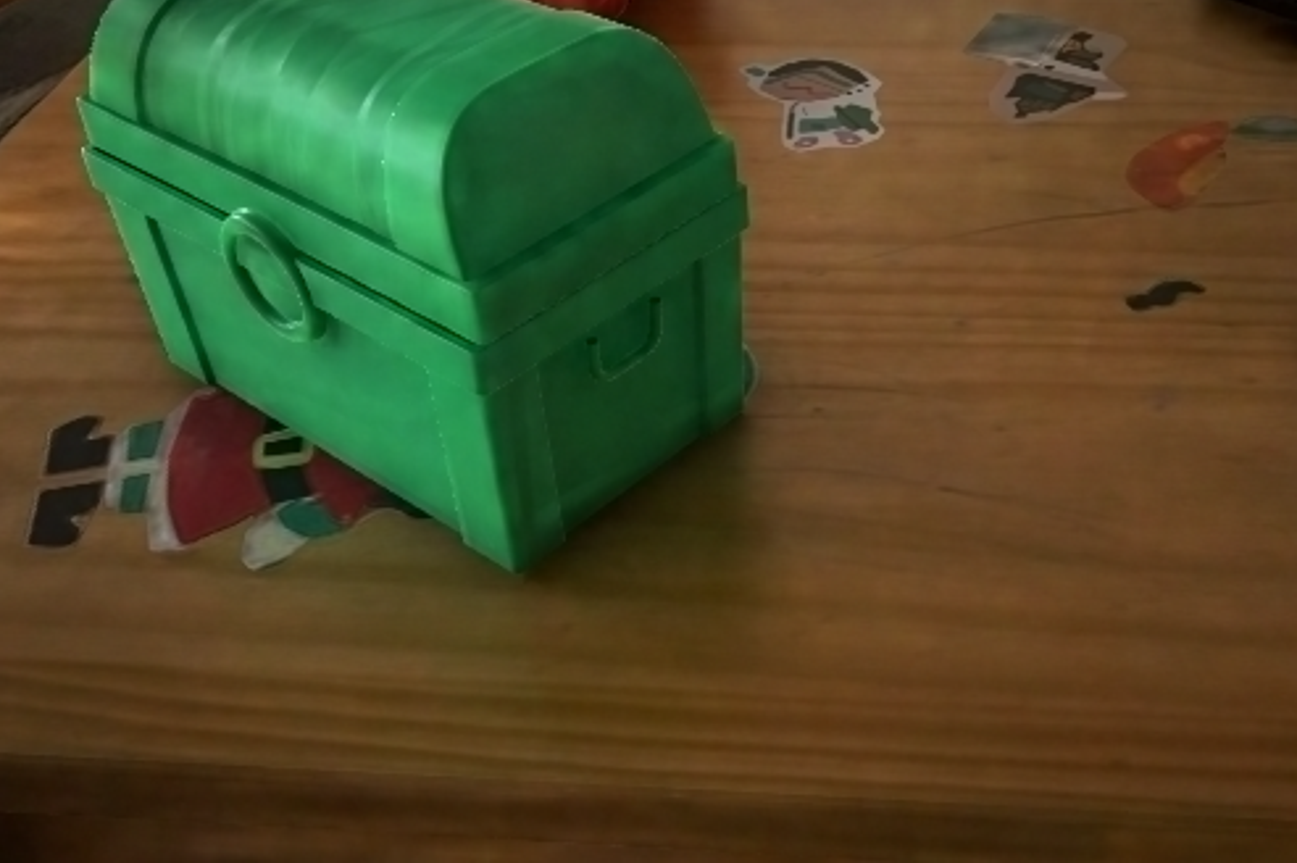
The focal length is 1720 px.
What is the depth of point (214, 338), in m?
0.405
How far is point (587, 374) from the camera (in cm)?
35.1
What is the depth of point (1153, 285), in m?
0.435
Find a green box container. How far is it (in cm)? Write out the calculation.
Position in the image: (335, 246)
Endpoints: (107, 10), (744, 405)
Apparent span = √((744 − 107)² + (405 − 10)²) = 750 px
True span ≈ 16.2 cm
Distance = focal length × true span ÷ apparent span = 1720 × 16.2 ÷ 750 = 37.2 cm
